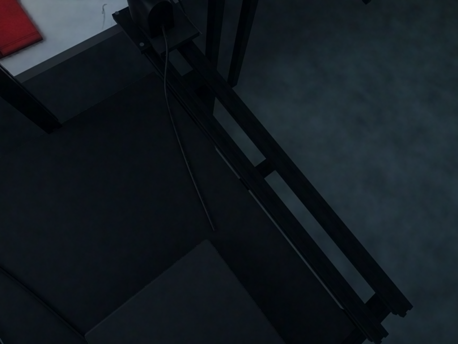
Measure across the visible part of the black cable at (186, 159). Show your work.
Actual span ~ 27.0 cm
Opposite edges: (168, 109), (213, 231)
Span in pixels = sqrt((213 - 168)**2 + (231 - 109)**2) = 130 px
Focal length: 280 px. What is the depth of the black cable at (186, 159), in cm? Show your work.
Distance = focal length * actual span / span in pixels = 280 * 27.0 / 130 = 58.2 cm
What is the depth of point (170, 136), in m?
0.587
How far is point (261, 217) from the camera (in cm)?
56.4
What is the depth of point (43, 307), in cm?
48.0
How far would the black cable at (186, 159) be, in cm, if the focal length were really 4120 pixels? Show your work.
Distance = focal length * actual span / span in pixels = 4120 * 27.0 / 130 = 855.7 cm
